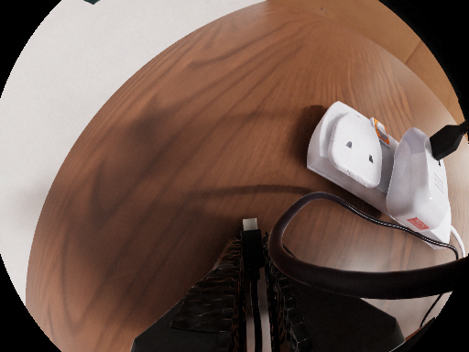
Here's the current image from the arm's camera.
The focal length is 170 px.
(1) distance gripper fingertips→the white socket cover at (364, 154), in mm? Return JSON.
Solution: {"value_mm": 88}
